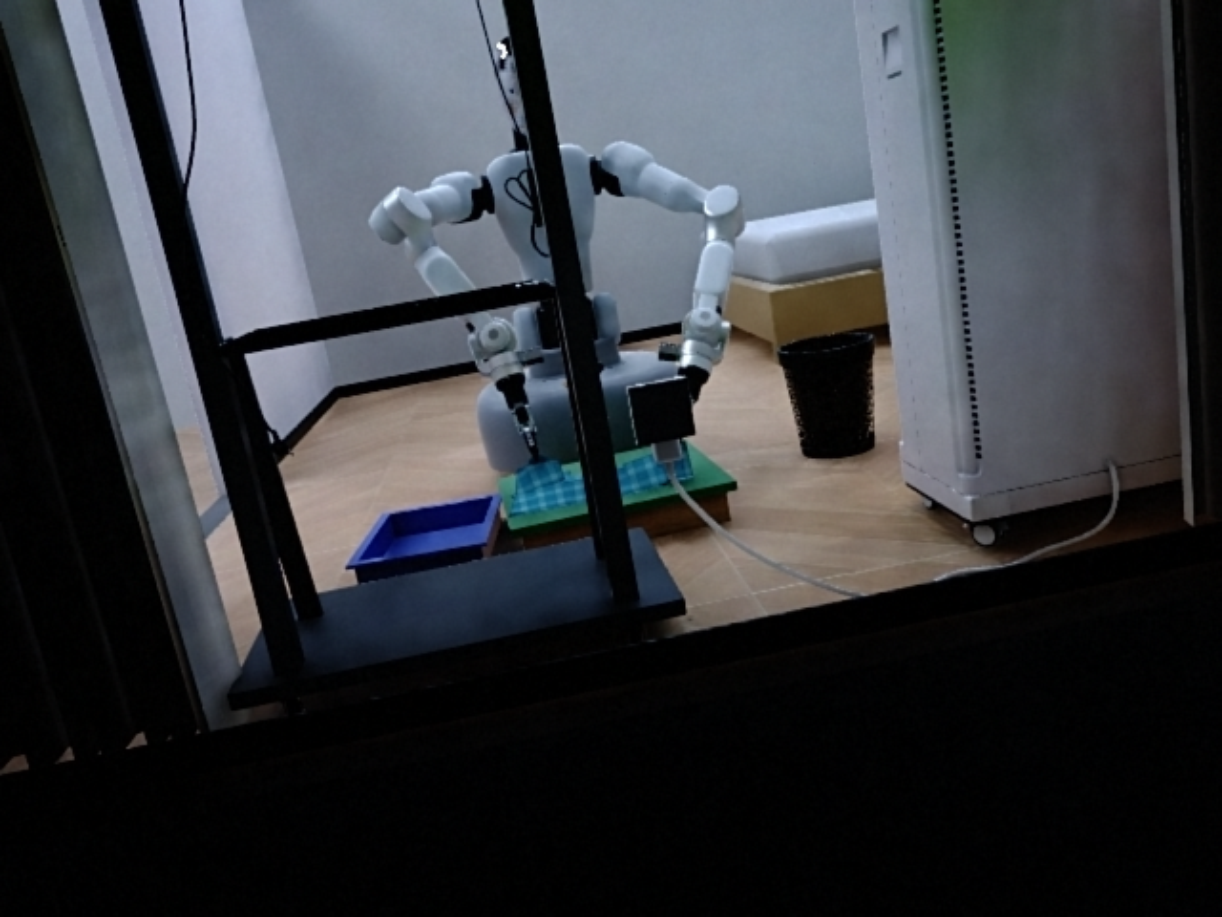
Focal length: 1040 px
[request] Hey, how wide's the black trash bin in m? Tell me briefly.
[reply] About 0.20 metres, judging by the image.
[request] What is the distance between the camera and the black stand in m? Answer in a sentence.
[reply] I'd estimate 1.62 metres.
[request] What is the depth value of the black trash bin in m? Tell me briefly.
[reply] Looks like 2.46 metres.
